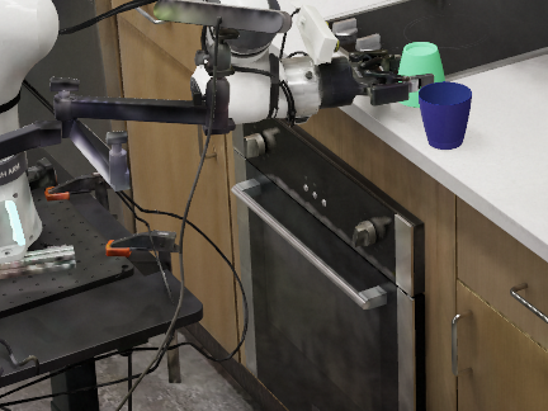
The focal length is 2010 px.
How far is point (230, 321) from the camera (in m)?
3.817
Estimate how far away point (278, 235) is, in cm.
344.3
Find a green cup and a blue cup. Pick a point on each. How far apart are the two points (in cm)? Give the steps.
Green cup: pixel (423, 62), depth ≈ 297.3 cm
Blue cup: pixel (452, 110), depth ≈ 286.3 cm
Offset in the image plane ≈ 8.1 cm
Depth offset = 297.3 − 286.3 = 11.0 cm
Distance = √(offset in the image plane² + depth offset²) = √(8.1² + 11.0²) = 13.7 cm
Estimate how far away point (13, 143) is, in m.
2.551
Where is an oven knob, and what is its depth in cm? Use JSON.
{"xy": [368, 234], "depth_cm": 309.3}
